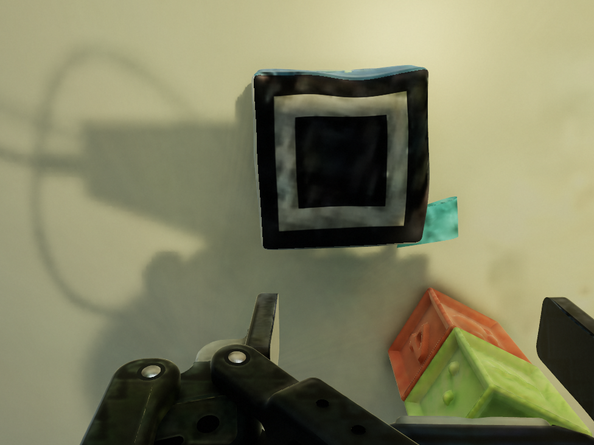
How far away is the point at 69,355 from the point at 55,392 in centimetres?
3.2

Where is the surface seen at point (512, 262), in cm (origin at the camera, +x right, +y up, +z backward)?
(13.8, -2.6, -30.5)

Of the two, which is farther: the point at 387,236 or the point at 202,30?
the point at 202,30

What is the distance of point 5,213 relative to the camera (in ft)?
1.000

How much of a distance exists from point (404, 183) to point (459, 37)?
0.391ft

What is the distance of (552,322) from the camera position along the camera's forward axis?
0.148 m

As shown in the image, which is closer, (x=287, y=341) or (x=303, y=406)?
(x=303, y=406)

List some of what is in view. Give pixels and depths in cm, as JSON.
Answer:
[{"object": "orange building block", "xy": [407, 346], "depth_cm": 30.7}]

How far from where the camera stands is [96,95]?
0.284 m

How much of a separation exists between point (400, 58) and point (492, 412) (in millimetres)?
192

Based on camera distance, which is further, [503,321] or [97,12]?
[503,321]

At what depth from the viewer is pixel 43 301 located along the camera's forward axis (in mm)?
320

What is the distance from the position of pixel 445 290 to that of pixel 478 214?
54 mm

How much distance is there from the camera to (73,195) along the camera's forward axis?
0.301 meters

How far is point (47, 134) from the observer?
0.291m

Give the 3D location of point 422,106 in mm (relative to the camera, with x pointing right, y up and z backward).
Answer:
(53, 49, -200)

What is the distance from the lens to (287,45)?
274 millimetres

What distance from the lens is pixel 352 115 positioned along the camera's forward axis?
20.4cm
